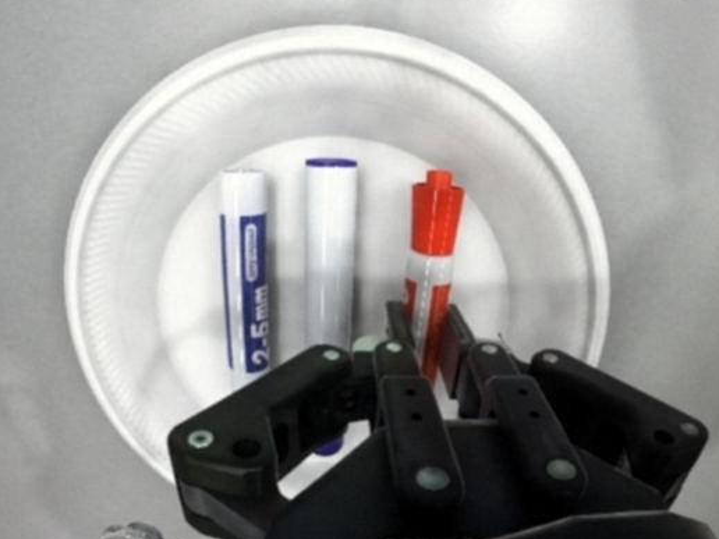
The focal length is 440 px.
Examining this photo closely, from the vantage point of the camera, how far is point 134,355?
17.6 centimetres

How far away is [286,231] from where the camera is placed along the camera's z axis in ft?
0.57

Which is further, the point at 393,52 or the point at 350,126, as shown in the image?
the point at 350,126

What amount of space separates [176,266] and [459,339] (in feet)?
0.39

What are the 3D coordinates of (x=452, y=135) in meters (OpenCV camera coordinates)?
(0.033, -0.047, 0.149)

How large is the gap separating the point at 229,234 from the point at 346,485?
105mm

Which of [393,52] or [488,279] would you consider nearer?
[393,52]

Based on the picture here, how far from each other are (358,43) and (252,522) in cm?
13.1

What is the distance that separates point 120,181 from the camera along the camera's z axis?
144 mm

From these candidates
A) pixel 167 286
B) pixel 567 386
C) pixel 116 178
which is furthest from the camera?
pixel 167 286

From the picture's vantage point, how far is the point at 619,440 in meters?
0.11

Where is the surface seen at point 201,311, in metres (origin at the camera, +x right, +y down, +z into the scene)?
(-0.068, 0.018, 0.182)

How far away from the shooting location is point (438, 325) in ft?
0.52

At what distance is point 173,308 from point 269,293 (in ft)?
0.15

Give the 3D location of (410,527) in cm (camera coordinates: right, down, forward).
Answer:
(0.9, 4.4, 6.7)

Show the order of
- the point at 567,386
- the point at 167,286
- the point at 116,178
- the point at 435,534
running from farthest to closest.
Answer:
the point at 167,286, the point at 116,178, the point at 567,386, the point at 435,534

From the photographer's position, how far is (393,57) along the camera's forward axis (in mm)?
129

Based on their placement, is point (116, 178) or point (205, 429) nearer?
point (205, 429)

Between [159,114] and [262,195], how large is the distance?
4.7 cm

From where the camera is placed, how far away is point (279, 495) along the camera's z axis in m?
0.08

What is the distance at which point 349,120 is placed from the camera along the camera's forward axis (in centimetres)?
15.4

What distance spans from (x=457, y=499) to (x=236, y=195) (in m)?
0.12

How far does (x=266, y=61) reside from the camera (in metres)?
0.13
